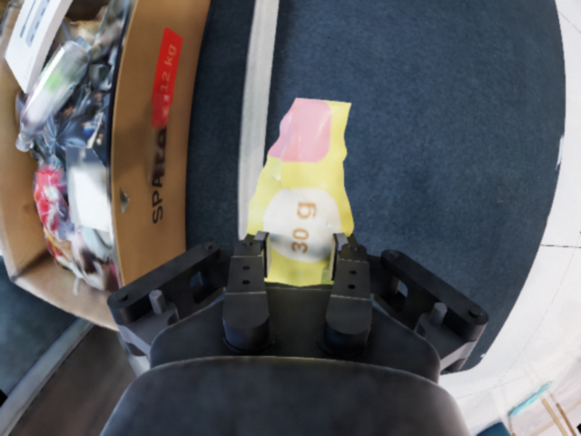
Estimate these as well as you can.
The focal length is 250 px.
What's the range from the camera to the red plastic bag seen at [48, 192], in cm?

~25.9 cm

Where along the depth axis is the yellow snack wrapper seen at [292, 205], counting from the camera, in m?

~0.128 m

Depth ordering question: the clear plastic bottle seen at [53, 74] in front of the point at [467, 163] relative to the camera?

Yes

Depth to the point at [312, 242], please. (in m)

~0.133 m

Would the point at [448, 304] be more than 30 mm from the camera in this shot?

Yes

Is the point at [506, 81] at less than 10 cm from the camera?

No

